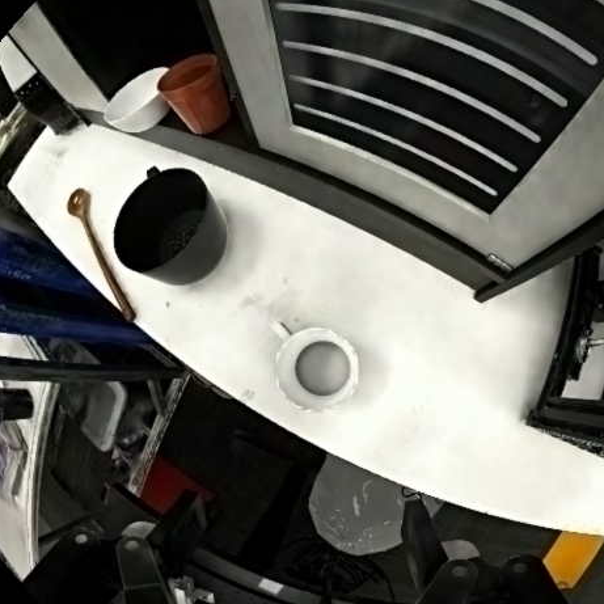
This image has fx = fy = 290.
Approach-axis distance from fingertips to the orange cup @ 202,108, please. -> 13.8 centimeters forward.
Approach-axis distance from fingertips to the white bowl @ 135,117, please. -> 15.0 centimeters forward.
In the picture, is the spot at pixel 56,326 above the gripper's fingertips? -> Yes.
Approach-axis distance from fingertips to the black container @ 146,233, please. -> 20.8 centimeters forward.
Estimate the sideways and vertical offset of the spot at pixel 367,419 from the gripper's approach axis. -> 5.2 centimeters right; 3.6 centimeters down.
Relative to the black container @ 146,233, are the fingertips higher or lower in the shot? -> Lower.
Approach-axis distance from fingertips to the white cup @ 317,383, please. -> 19.2 centimeters forward.
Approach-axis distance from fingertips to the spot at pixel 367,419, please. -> 18.6 centimeters forward.
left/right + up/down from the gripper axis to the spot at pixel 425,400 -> 11.6 centimeters right; 1.7 centimeters down.
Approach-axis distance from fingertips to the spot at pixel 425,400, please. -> 18.8 centimeters forward.
